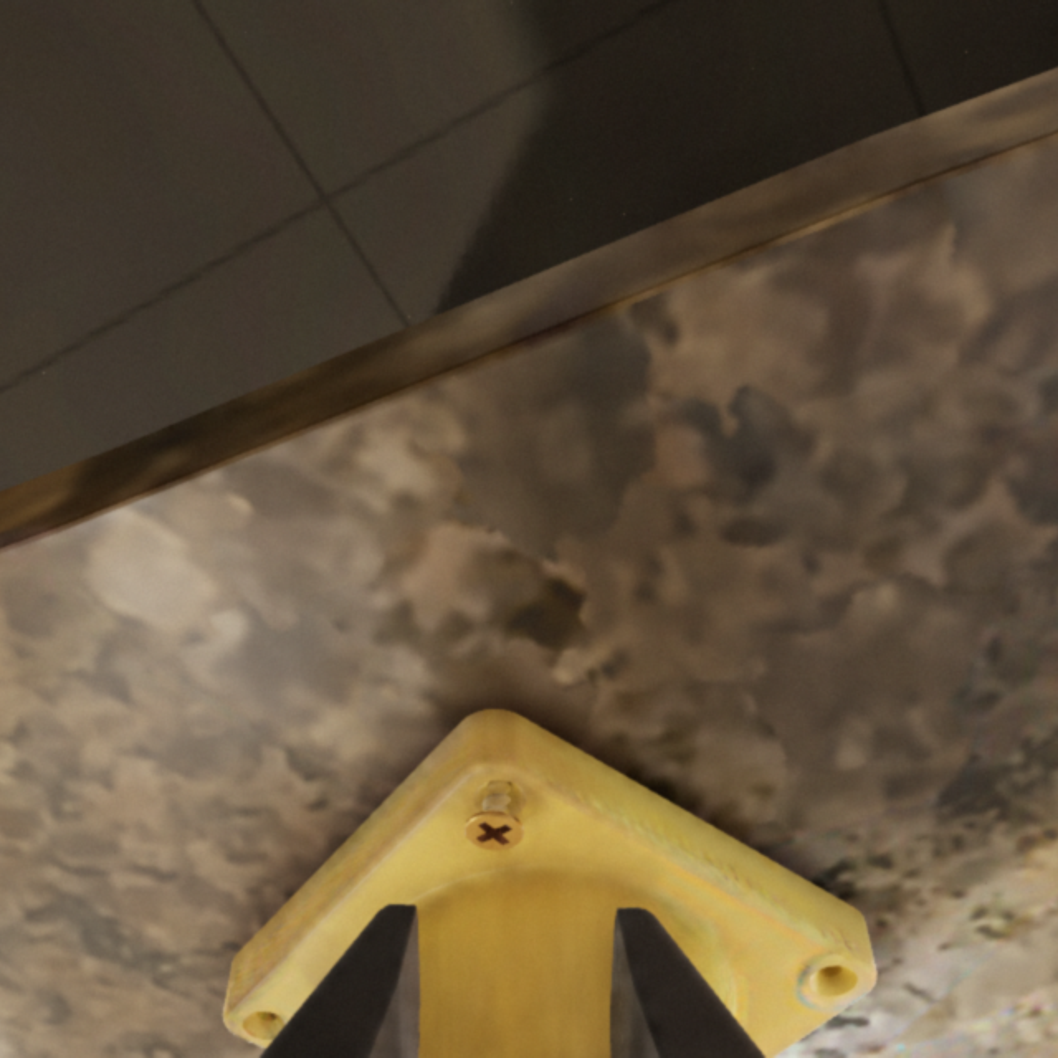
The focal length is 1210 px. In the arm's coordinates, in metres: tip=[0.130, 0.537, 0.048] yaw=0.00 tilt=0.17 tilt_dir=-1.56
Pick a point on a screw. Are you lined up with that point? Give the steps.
Screw: pixel (481, 827)
Going straight down, the gripper lands at: (517, 771)
Offset right in the image: about -0.004 m
Offset up in the image: about -0.004 m
Image right, in the arm's axes = (cos(yaw), sin(yaw)) = (cos(0.00), sin(0.00)) = (1.000, 0.000)
Image up, in the arm's axes = (-sin(yaw), cos(yaw)) = (0.000, 1.000)
Move = offset right * image right + offset up * image up = -0.004 * (1.000, 0.000) + (-0.004) * (0.000, 1.000) = (-0.004, -0.004) m
New position = tip + move = (0.130, 0.537) + (-0.004, -0.004) = (0.126, 0.533) m
Length of the move = sqrt((-0.004)^2 + (-0.004)^2) = 0.006 m
Lined up (within 0.02 m)? 0.006 < 0.02, so yes
